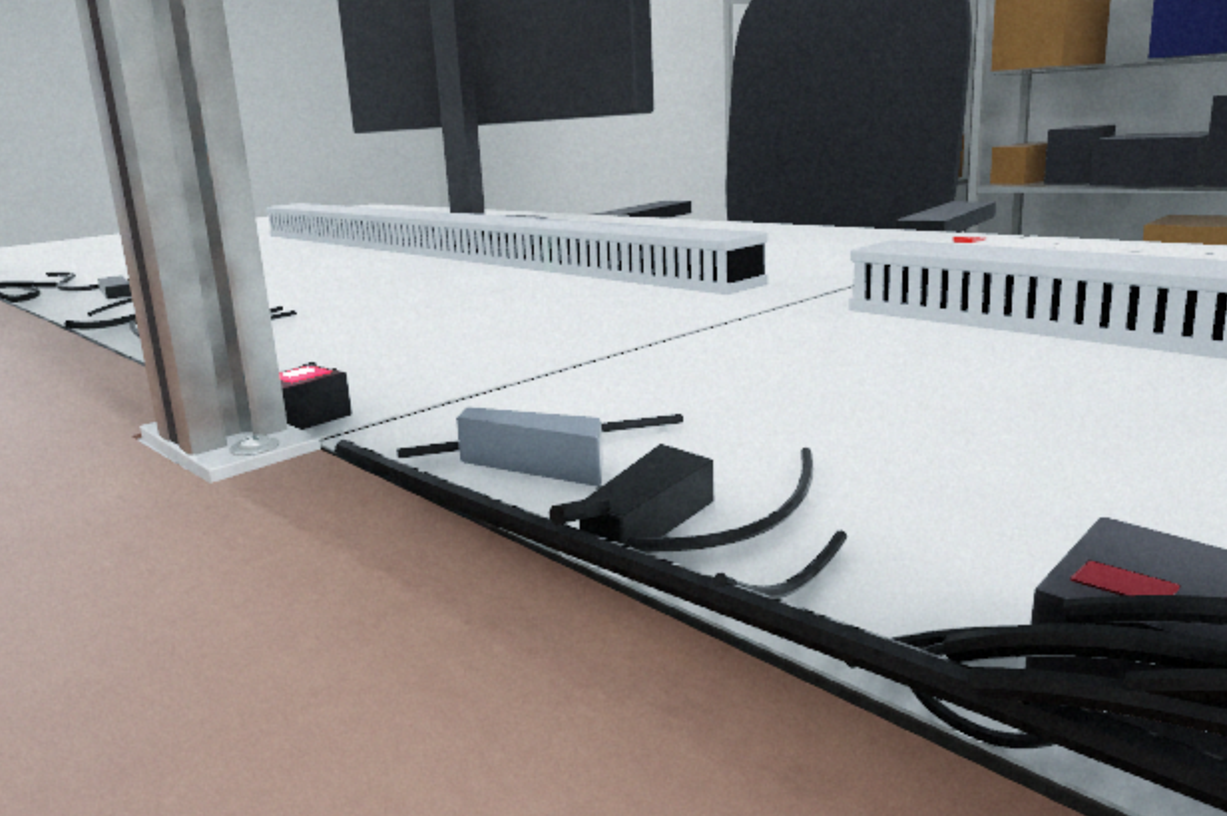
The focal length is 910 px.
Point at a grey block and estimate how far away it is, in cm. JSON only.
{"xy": [564, 440], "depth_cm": 33.3}
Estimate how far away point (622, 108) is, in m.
0.94
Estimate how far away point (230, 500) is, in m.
0.31
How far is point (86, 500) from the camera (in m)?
0.32
